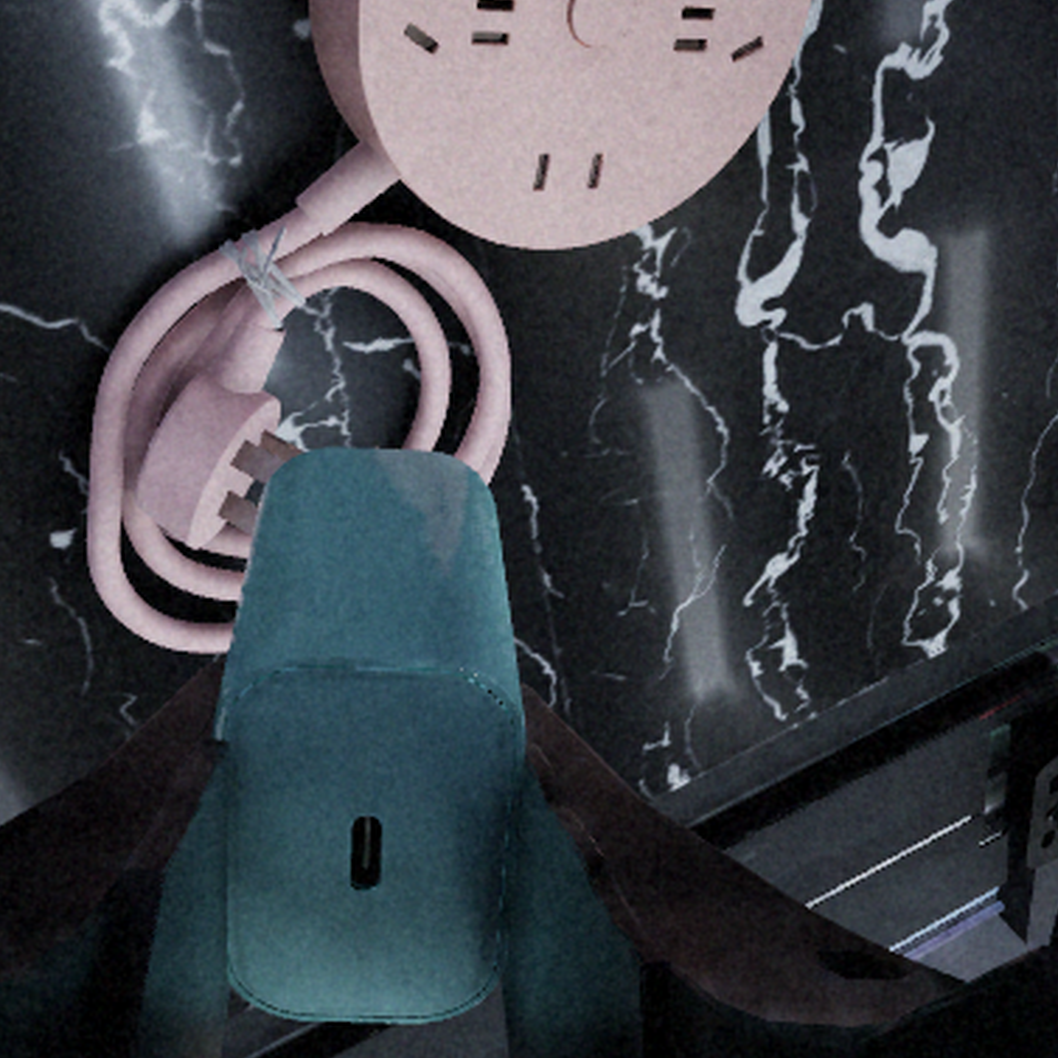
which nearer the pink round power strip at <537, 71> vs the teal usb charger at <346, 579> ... The teal usb charger.
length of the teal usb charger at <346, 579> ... 5.7 centimeters.
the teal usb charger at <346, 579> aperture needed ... 2.7 centimeters.
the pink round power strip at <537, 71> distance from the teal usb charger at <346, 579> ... 16.0 centimeters.
